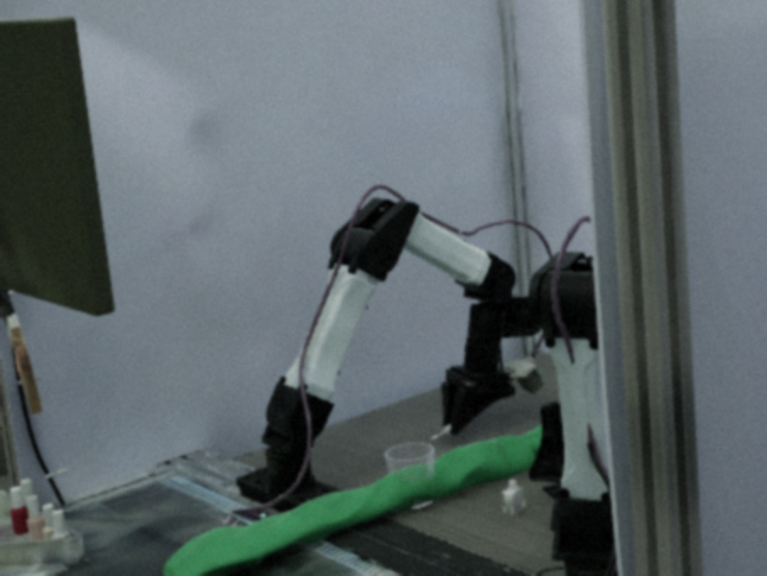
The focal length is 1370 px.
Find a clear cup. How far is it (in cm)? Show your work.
Location: (409, 470)
Edge pixels: (387, 464), (434, 464)
Apparent span = 434 − 387 = 47 px
Real span ≈ 6.7 cm
Depth = focal length × real span / apparent span = 1370 × 6.7 / 47 = 195.3 cm
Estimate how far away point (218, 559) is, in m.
1.758
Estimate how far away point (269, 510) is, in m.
1.984
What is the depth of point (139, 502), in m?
2.052
